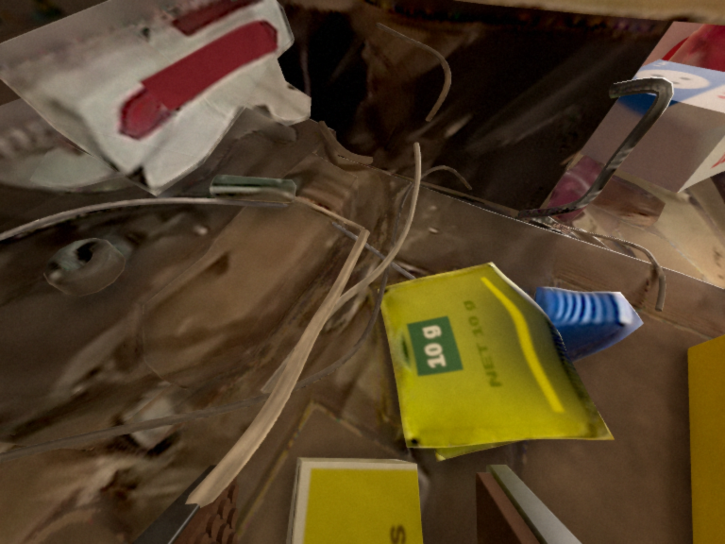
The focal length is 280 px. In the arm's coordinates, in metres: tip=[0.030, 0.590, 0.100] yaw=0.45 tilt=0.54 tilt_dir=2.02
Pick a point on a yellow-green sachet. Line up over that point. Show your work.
Yellow-green sachet: pixel (463, 330)
Spot straight below the gripper: (358, 503)
Gap right in the picture ≈ 0.034 m
Gap up in the picture ≈ 0.046 m
Picture right, in the arm's axes = (cos(yaw), sin(yaw)) = (cos(0.45), sin(0.45)) = (0.900, 0.435)
Picture up, in the arm's axes = (-sin(yaw), cos(yaw)) = (-0.435, 0.900)
Move = gap right × picture right + gap up × picture up = 0.034 × (0.900, 0.435) + 0.046 × (-0.435, 0.900) = (0.011, 0.056) m
Goal = tip + move = (0.030, 0.590) + (0.011, 0.056) = (0.041, 0.646) m
Length of the move = √(0.011² + 0.056²) = 0.057 m
Already lined up (within 0.02 m)? 0.057 ≥ 0.02, so no
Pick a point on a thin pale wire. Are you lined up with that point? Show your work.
Thin pale wire: pixel (224, 201)
Spot straight below the gripper: (358, 503)
Gap right in the picture ≈ -0.056 m
Gap up in the picture ≈ 0.096 m
Picture right, in the arm's axes = (cos(yaw), sin(yaw)) = (cos(0.45), sin(0.45)) = (0.900, 0.435)
Picture up, in the arm's axes = (-sin(yaw), cos(yaw)) = (-0.435, 0.900)
Move = gap right × picture right + gap up × picture up = -0.056 × (0.900, 0.435) + 0.096 × (-0.435, 0.900) = (-0.092, 0.062) m
Goal = tip + move = (0.030, 0.590) + (-0.092, 0.062) = (-0.062, 0.652) m
Length of the move = √((-0.092)² + 0.062²) = 0.111 m
Lined up (within 0.02 m)? 0.111 ≥ 0.02, so no
